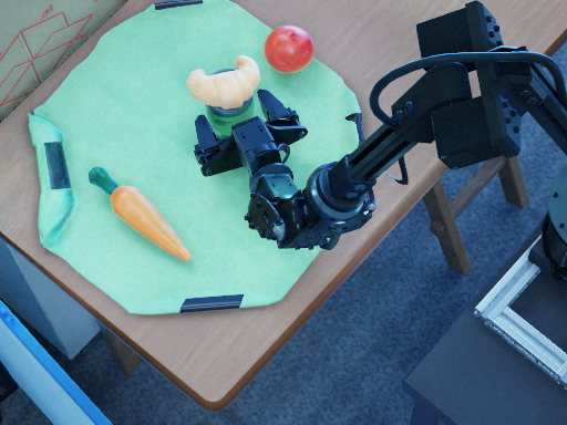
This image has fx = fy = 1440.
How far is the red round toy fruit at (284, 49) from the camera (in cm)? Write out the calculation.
Real span ≈ 4.7 cm
Endpoints: (263, 49), (314, 49)
Span in the image = 314 − 263 = 51 px
Depth = focal length × real span ÷ span in the image = 1440 × 4.7 ÷ 51 = 132.7 cm
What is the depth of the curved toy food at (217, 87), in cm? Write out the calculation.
Real span ≈ 6.1 cm
Endpoints: (192, 96), (258, 75)
Span in the image = √((258 − 192)² + (96 − 75)²) = 69 px
Depth = focal length × real span ÷ span in the image = 1440 × 6.1 ÷ 69 = 127.3 cm
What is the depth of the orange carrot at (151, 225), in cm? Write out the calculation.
Real span ≈ 12.1 cm
Endpoints: (93, 167), (188, 262)
Span in the image = √((188 − 93)² + (262 − 167)²) = 134 px
Depth = focal length × real span ÷ span in the image = 1440 × 12.1 ÷ 134 = 130.0 cm
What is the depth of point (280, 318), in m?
1.265
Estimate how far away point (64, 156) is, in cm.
132.7
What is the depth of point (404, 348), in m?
1.981
